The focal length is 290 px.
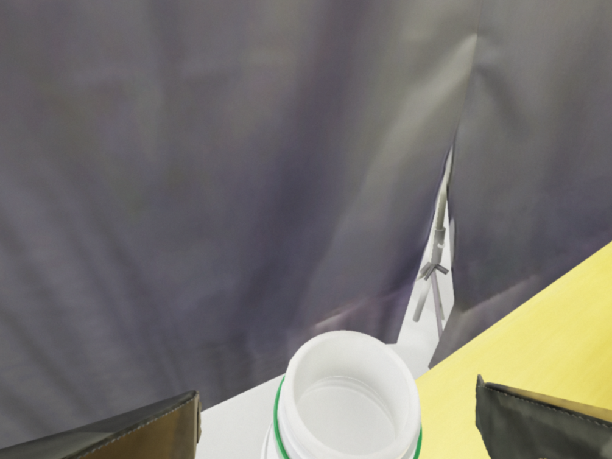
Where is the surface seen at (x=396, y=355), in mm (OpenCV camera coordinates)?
(26, 38, 82)

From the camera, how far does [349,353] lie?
92 millimetres

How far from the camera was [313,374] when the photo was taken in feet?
0.31

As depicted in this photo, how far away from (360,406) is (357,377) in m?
0.04

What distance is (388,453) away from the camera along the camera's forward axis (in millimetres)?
62

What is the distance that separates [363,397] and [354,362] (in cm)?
3.3

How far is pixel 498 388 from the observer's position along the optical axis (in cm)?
6.8

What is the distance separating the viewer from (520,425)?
60 millimetres

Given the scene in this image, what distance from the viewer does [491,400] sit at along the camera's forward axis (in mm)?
69

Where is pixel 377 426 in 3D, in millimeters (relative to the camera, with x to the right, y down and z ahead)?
(31, 88, 123)

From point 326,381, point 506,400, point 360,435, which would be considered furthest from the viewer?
point 360,435

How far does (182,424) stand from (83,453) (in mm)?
30

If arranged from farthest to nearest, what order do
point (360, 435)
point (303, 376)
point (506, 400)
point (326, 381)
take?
point (360, 435) → point (326, 381) → point (303, 376) → point (506, 400)

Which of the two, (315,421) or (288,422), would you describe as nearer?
(288,422)

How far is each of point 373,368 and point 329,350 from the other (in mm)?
15

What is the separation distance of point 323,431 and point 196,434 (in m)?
0.10

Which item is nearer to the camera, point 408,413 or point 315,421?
point 408,413

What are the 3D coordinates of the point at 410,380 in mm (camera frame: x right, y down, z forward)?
(28, 42, 76)

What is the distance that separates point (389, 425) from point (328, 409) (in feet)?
0.12

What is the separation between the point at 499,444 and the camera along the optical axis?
6.6cm

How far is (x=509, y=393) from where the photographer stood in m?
0.06

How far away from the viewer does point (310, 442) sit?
6.4cm
